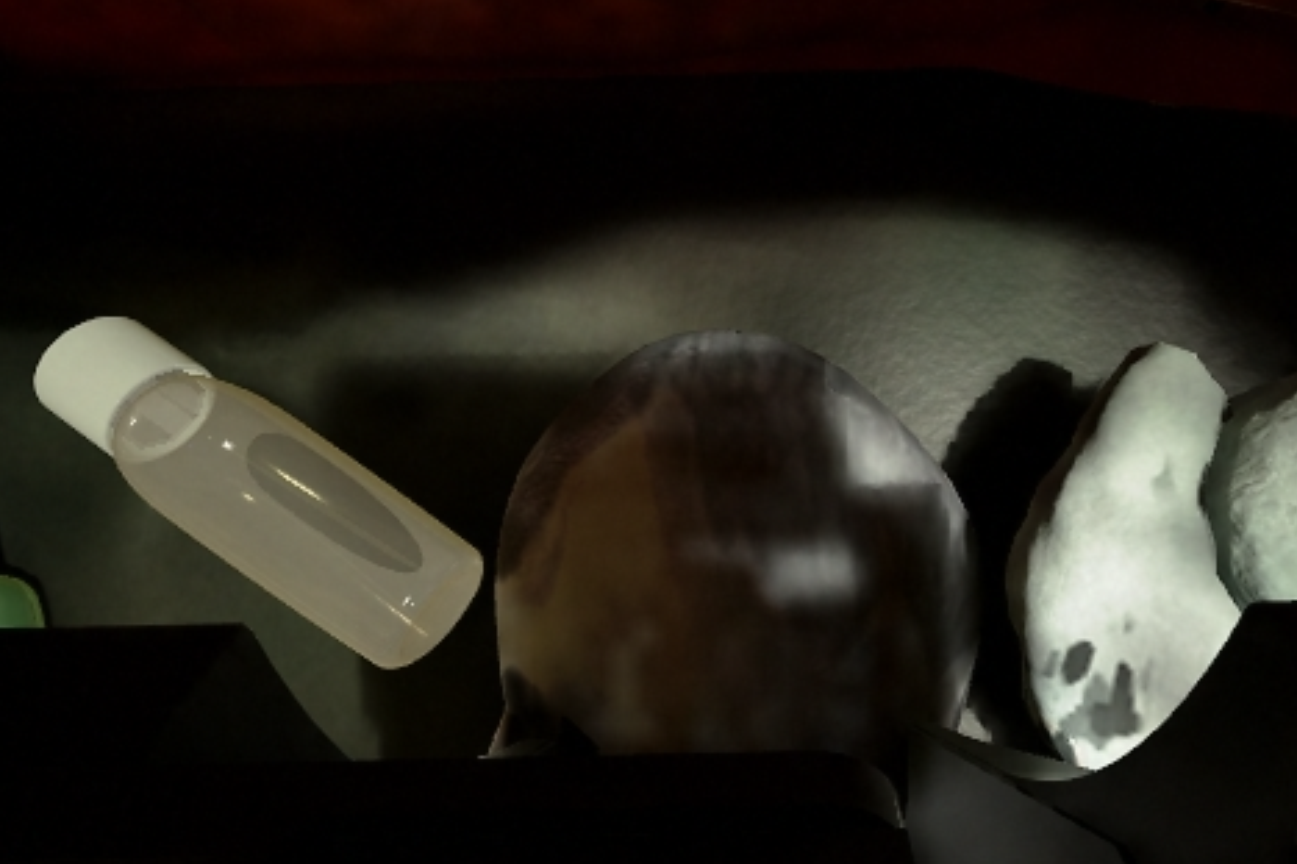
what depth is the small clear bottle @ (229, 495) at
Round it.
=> ~6 inches
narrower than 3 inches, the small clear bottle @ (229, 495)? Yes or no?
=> yes
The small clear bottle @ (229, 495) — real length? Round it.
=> ~3 inches
